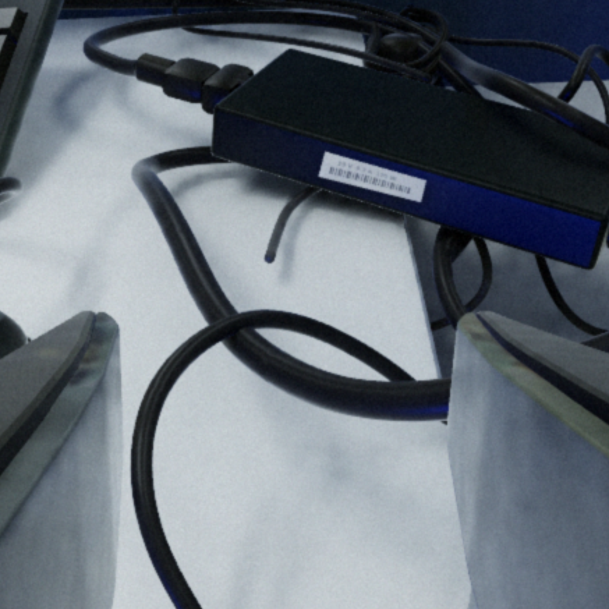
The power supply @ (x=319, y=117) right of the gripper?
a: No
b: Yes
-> b
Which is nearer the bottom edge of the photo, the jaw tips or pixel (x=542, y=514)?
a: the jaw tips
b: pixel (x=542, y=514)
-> b
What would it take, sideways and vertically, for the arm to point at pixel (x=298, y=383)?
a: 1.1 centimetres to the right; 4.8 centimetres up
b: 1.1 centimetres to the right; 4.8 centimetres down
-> b
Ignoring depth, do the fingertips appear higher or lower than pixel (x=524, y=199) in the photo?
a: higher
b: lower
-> b
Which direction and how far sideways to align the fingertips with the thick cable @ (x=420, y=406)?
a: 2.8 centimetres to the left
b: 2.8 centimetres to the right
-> b
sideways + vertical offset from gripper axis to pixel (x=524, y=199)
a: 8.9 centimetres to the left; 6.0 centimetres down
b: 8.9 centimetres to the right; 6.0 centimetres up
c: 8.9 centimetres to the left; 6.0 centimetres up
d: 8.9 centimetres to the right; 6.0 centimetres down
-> d
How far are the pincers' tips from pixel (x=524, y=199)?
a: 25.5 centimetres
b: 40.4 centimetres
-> a
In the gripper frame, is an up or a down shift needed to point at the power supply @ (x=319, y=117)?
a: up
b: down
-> b
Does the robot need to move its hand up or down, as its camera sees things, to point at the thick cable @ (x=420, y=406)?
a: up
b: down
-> b
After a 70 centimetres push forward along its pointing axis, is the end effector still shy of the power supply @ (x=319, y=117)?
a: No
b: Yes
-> a
